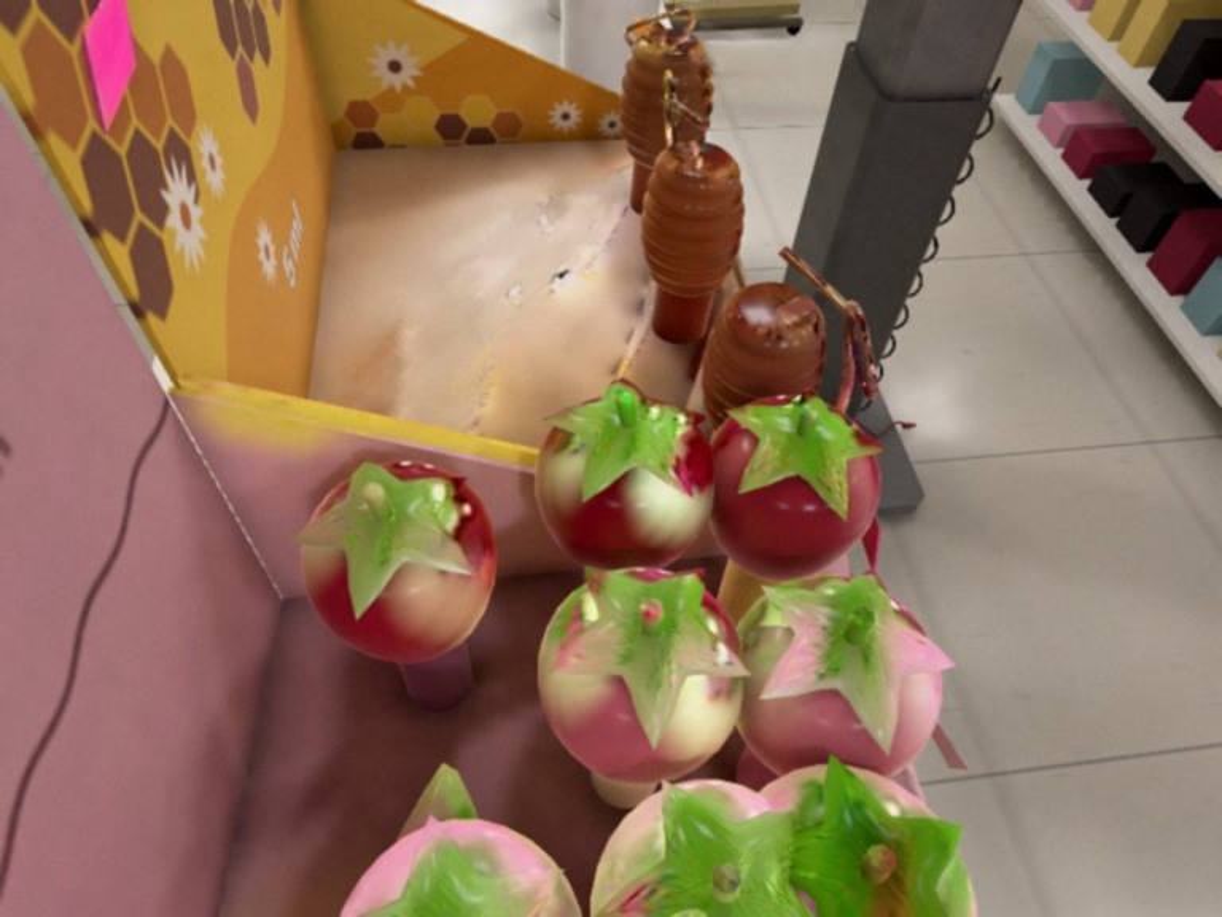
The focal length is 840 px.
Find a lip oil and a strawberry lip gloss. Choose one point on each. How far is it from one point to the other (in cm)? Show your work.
Lip oil: at (702, 253), depth ~ 22.6 cm
Strawberry lip gloss: at (412, 538), depth ~ 13.8 cm
Offset in the image plane ~ 8.9 cm
Depth offset = 22.6 - 13.8 = 8.8 cm
Straight-line distance = sqrt(offset in the image plane**2 + depth offset**2) = sqrt(8.9**2 + 8.8**2) = 12.5 cm
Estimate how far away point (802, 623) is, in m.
0.133
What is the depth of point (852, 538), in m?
0.158
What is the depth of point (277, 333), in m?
0.218
